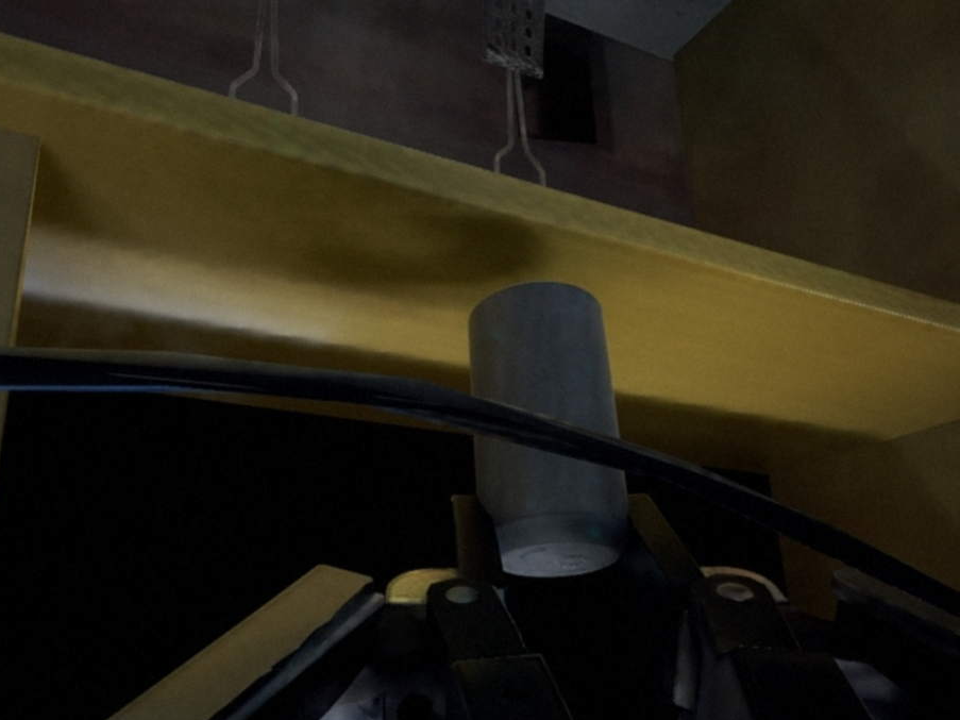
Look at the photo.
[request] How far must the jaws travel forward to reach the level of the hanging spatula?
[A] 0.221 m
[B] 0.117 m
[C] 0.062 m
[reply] [A]
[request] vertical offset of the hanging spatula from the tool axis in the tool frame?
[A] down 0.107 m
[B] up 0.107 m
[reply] [B]
